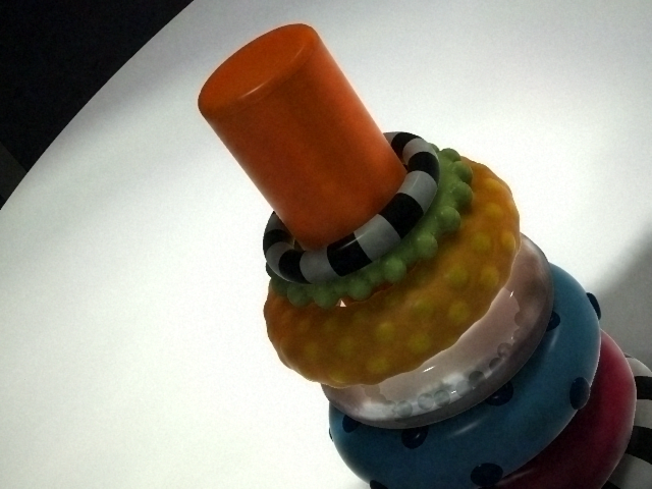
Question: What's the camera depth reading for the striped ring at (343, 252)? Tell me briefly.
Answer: About 0.299 meters.

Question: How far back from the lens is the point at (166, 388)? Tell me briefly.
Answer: Close to 0.580 meters.

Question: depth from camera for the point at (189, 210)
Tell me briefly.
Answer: Roughly 0.731 meters from the viewpoint.

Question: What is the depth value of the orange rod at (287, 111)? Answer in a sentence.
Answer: The orange rod at (287, 111) sits about 0.288 meters away.

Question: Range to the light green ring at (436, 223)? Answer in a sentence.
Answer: I'd estimate 0.304 meters.

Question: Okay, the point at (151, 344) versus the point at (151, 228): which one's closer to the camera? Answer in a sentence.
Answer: The point at (151, 344) is nearer the lens.

